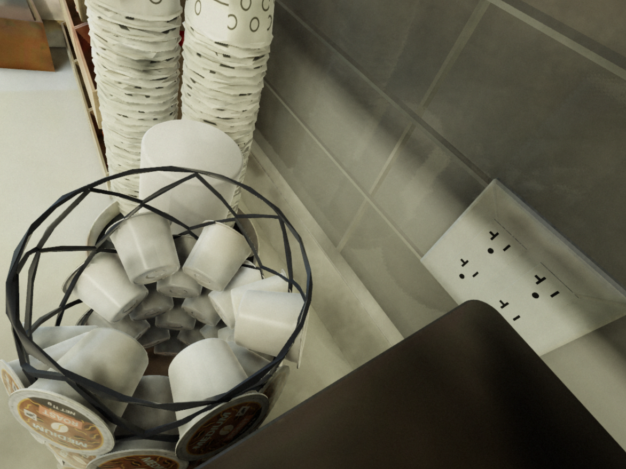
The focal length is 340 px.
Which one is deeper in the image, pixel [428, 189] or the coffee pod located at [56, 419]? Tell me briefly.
Looks like pixel [428, 189].

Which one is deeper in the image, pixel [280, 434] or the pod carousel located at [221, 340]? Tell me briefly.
Looks like the pod carousel located at [221, 340].

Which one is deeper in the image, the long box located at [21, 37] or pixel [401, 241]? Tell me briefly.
Looks like the long box located at [21, 37].

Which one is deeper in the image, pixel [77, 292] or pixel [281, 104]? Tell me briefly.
Looks like pixel [281, 104].

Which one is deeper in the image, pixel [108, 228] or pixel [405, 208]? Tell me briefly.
Looks like pixel [405, 208].

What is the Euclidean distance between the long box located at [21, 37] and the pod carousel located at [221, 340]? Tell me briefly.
About 77.9 centimeters, straight-line.

